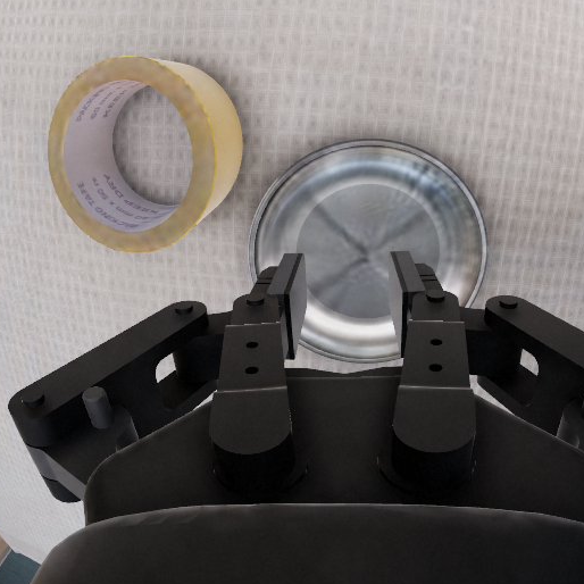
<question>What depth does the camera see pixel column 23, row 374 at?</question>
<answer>Looks like 34.7 centimetres.</answer>
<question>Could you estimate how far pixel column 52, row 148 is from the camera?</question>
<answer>I'd say 20.2 centimetres.</answer>
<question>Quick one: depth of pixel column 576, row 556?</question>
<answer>Approximately 2.5 centimetres.</answer>
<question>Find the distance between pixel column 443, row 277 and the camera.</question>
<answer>Maybe 26.0 centimetres.</answer>
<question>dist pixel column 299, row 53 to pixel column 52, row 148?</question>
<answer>14.3 centimetres or so.</answer>
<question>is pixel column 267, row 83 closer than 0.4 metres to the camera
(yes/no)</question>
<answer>yes</answer>
